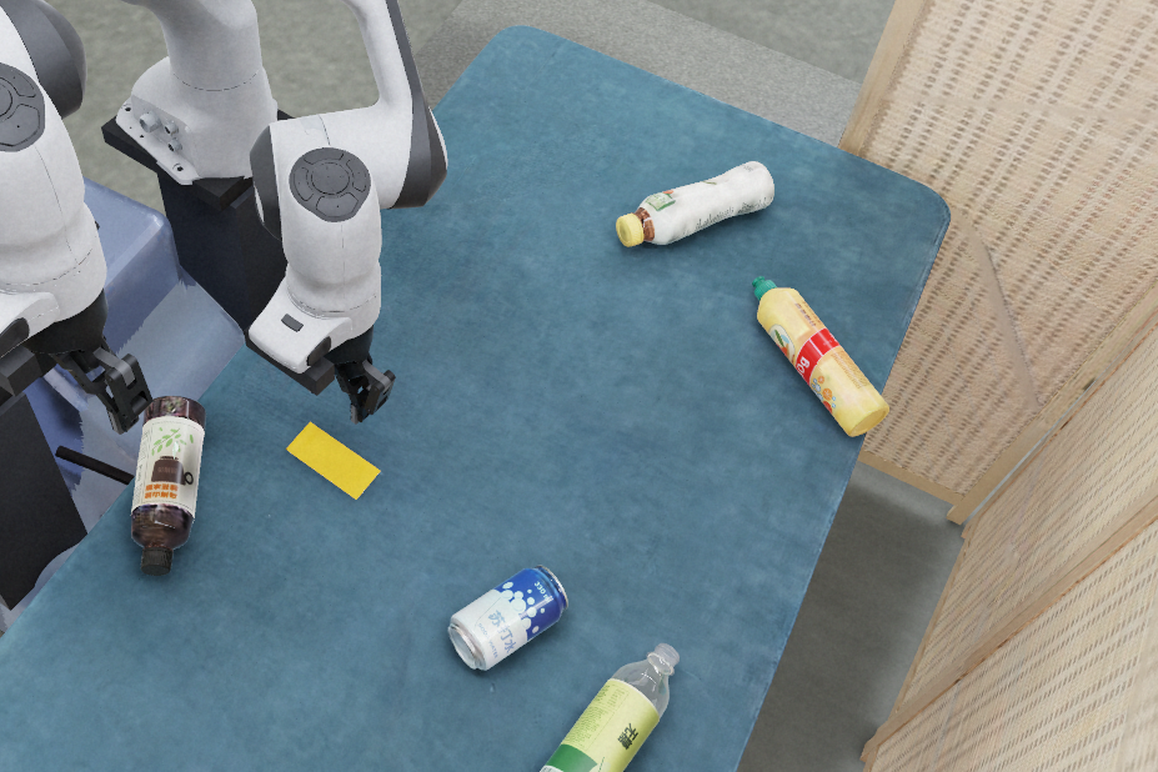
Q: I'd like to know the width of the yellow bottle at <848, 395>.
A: 0.2 ft.
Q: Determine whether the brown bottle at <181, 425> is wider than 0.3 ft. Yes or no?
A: No.
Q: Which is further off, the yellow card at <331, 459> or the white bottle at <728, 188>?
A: The white bottle.
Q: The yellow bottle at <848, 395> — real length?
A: 0.7 ft.
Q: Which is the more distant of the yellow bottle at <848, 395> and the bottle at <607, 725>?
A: The yellow bottle.
